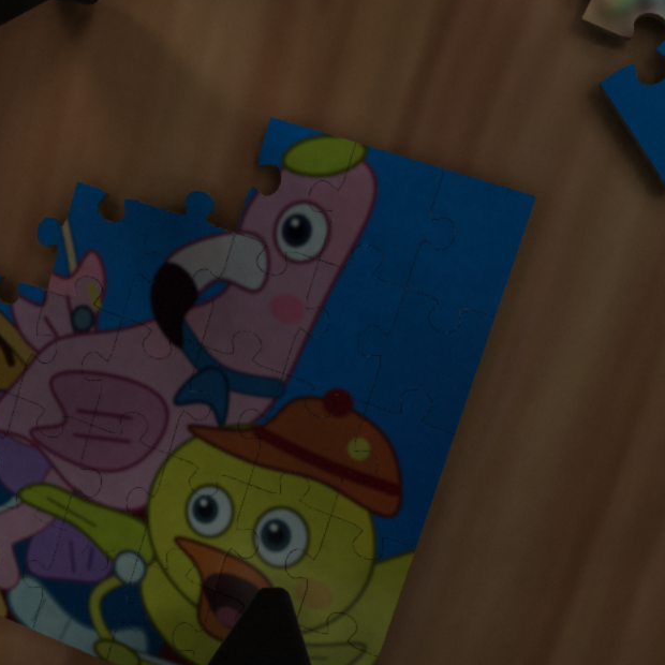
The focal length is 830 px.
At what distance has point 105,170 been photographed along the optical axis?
0.480 ft

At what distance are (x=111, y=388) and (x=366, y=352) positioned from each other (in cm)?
4.6

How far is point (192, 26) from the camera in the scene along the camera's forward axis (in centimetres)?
14.2

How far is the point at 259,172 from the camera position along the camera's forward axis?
0.141 metres

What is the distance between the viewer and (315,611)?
0.464ft

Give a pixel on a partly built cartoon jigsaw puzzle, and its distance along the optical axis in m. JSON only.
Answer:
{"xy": [240, 505], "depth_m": 0.143}

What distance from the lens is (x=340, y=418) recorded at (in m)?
0.139

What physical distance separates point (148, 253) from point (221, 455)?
0.038 meters

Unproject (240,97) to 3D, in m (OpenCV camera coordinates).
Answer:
(-0.016, -0.040, 0.141)

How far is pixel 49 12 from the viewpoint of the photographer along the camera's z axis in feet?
0.481

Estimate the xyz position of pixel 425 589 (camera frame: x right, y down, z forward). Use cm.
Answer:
(1.6, 4.3, 14.0)

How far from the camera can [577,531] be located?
135mm

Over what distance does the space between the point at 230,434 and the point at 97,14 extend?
0.254 feet

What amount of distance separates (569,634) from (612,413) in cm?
3.7

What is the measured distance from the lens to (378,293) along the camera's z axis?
5.36 inches
